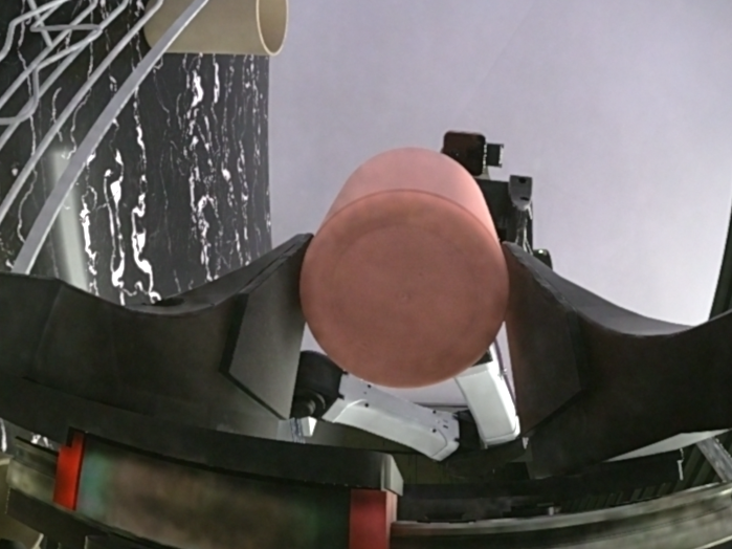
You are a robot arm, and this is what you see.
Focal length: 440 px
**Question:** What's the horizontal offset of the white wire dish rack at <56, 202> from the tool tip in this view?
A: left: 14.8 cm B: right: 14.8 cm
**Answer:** A

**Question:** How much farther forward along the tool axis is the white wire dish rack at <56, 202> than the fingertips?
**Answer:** 0.5 cm.

